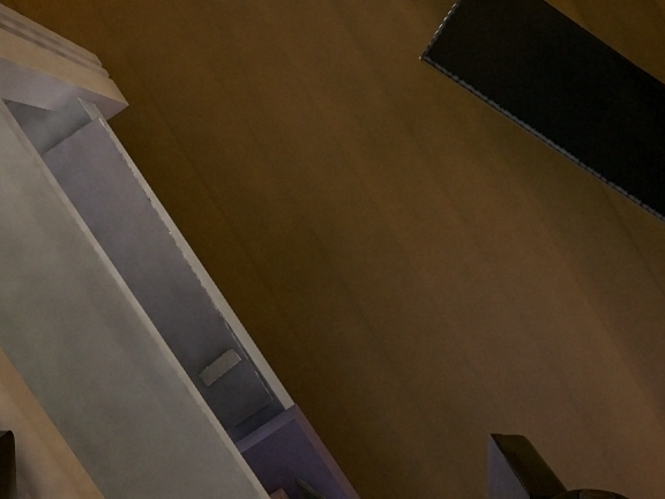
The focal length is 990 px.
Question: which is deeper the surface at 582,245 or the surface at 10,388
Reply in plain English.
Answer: The surface at 582,245 is farther.

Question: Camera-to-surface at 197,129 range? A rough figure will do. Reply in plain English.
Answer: About 81 centimeters.

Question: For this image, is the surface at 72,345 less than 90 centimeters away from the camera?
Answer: Yes.

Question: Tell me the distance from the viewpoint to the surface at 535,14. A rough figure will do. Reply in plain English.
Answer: 67 centimeters, roughly.

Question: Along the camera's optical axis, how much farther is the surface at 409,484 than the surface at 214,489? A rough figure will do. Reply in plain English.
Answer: Looks like 34 centimeters.

